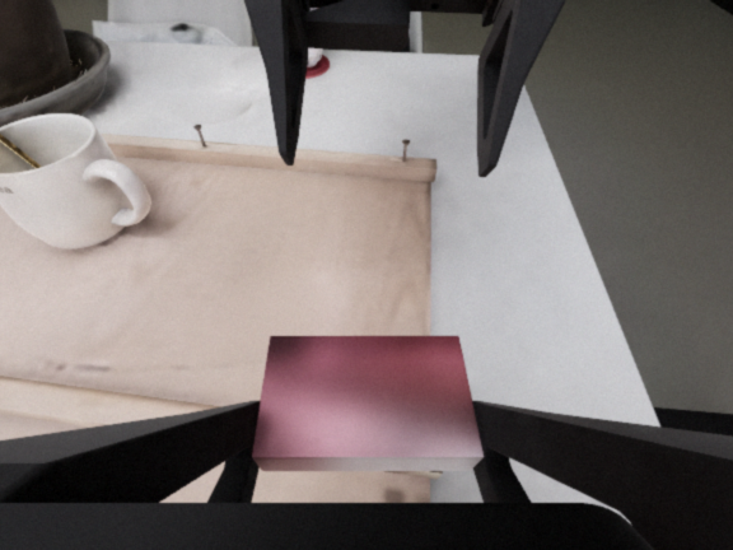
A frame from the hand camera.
(1) Quick one: depth of the surface at (12, 373)? Roughly is fine. Write numbers in words.
Solution: Twenty-four centimetres.
(2) I'd like the distance from the camera to the surface at (378, 461). Roughly is fine. Write numbers in words.
Solution: Ten centimetres.
(3) Who is nearer to the camera, the eraser at (383, 409) or the white mug at (98, 194)?
Solution: The eraser.
(4) What's the straight distance from the eraser at (383, 409) over to the white mug at (98, 194)? Roughly is fine. Write numbers in words.
Solution: Thirty centimetres.
